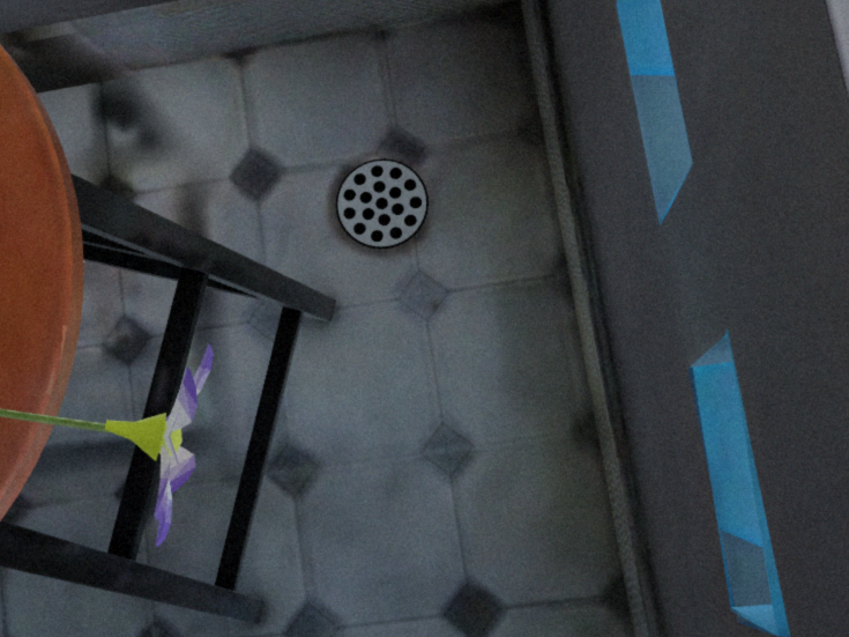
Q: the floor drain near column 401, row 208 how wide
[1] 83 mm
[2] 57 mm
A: [1] 83 mm
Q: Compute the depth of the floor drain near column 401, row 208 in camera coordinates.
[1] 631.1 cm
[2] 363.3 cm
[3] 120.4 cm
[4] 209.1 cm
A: [3] 120.4 cm
